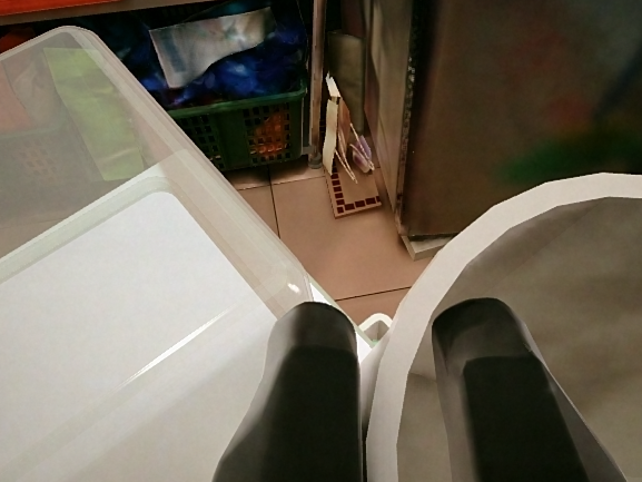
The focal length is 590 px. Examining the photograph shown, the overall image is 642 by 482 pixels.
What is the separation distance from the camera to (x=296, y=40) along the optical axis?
1028 mm

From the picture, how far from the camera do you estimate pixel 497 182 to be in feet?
3.315

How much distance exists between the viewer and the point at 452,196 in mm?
1035

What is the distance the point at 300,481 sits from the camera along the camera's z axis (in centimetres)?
5.3

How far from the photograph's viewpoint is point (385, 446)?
0.073 m

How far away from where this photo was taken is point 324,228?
4.031 feet

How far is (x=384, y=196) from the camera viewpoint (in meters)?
1.265

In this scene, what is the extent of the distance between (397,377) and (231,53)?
3.369 ft

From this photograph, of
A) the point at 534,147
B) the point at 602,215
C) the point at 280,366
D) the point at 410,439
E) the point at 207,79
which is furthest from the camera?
the point at 207,79

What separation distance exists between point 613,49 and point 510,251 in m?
0.803

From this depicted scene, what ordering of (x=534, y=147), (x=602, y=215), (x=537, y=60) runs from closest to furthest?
(x=602, y=215) < (x=537, y=60) < (x=534, y=147)

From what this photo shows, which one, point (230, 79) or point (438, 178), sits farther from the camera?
point (230, 79)

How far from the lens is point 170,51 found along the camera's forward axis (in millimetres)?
1007

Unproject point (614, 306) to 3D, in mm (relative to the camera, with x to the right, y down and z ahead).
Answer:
(64, 14, 126)

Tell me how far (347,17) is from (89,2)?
0.602 meters

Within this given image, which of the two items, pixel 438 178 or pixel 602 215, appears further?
pixel 438 178

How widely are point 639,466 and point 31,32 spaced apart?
1061 mm

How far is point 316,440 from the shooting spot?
5.8 cm

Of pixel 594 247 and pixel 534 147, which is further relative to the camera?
pixel 534 147

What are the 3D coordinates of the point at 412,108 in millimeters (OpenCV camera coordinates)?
(132, -191, 849)

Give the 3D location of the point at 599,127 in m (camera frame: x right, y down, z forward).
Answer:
(0.437, -0.178, 0.917)

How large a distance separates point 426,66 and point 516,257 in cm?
71.2
